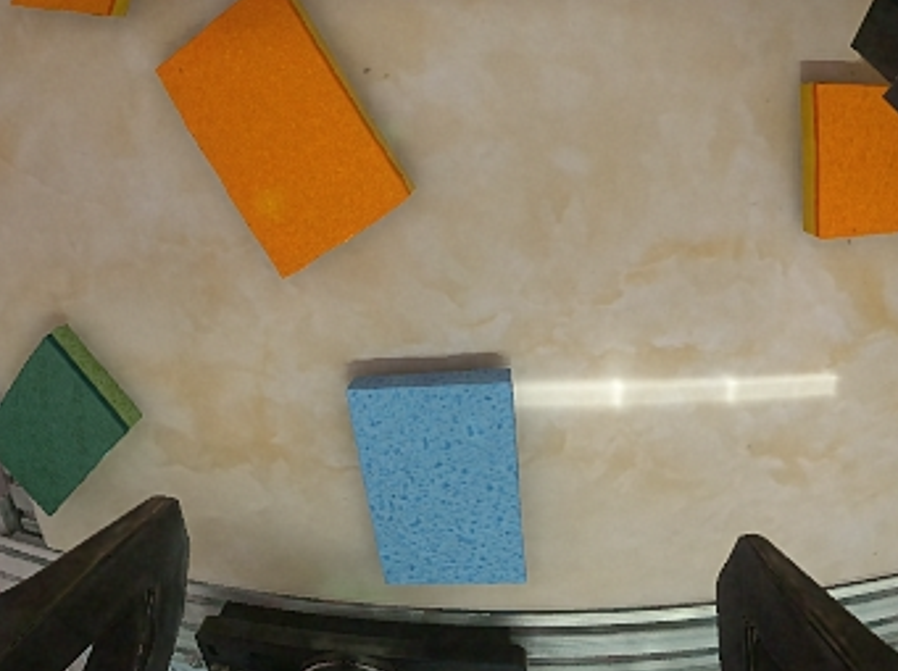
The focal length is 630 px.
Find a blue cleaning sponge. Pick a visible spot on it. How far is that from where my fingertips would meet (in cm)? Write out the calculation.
Where the fingertips would meet: at (453, 562), depth: about 9.2 cm
Blue cleaning sponge: at (430, 464), depth: about 28.4 cm
Ahead = object depth - fingertip depth = 28.4 - 9.2 = 19.2 cm
Right of the fingertips: about -2.0 cm
Down from the fingertips: about 4.4 cm
Straight-line distance = sqrt(ahead^2 + right^2 + down^2) = sqrt(19.2^2 + (-2.0)^2 + 4.4^2) = 19.8 cm
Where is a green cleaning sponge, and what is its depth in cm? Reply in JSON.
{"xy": [88, 422], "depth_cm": 28.4}
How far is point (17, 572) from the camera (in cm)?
34.8
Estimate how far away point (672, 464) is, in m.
0.299
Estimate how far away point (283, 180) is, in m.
0.249
